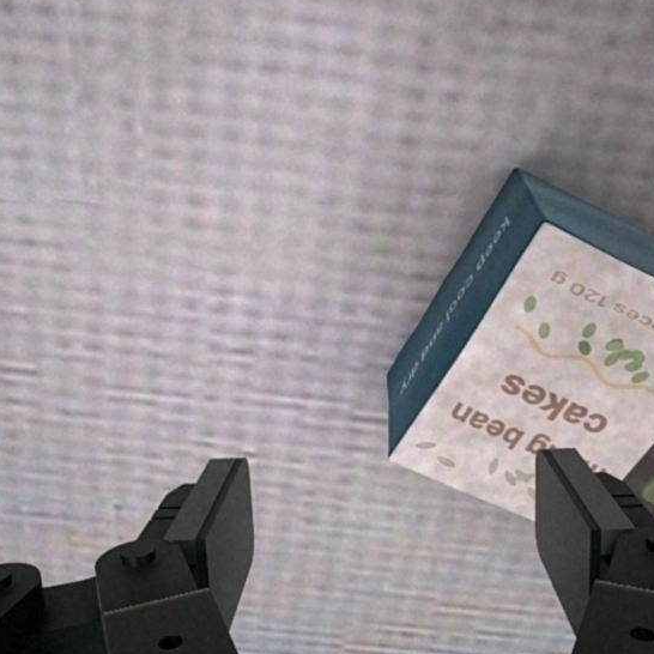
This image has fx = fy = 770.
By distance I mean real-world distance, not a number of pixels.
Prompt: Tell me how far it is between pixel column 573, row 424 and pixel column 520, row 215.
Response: around 2.7 inches

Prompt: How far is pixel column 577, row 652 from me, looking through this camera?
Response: around 3.0 inches

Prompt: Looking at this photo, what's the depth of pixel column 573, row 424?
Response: around 9.5 inches

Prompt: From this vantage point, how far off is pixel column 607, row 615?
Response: around 3.2 inches

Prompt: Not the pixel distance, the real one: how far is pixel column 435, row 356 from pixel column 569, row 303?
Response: around 1.9 inches

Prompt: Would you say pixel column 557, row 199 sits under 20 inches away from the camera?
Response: yes

